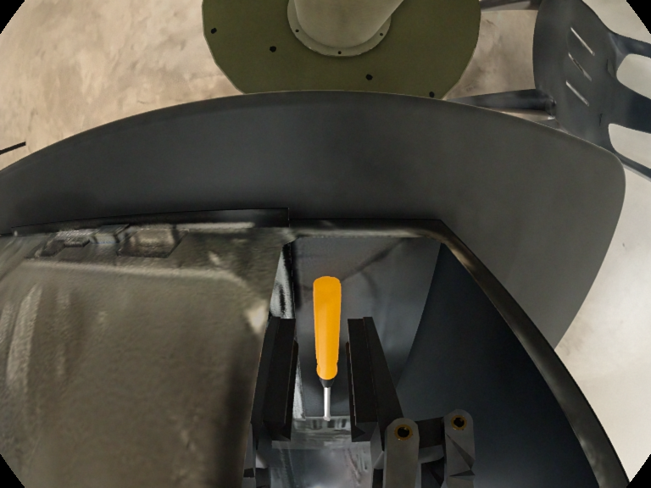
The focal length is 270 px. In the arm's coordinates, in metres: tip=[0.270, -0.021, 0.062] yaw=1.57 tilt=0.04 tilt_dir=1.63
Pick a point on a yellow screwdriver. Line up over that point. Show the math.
Yellow screwdriver: pixel (325, 335)
Spot straight below the gripper: (320, 311)
Error right in the picture ≈ 0.002 m
Error up in the picture ≈ -0.020 m
Picture right, in the arm's axes = (cos(yaw), sin(yaw)) = (cos(1.57), sin(1.57)) = (0.001, 1.000)
Picture up, in the arm's axes = (-sin(yaw), cos(yaw)) = (-1.000, 0.001)
Move = error right * picture right + error up * picture up = 0.002 * (0.001, 1.000) + (-0.020) * (-1.000, 0.001) = (0.020, 0.002) m
Target = tip + move = (0.270, -0.021) + (0.020, 0.002) = (0.290, -0.019) m
Length of the move = sqrt(0.020^2 + 0.002^2) = 0.02010 m
Lined up before the move (within 0.02 m)? 0.02010 >= 0.02, so no
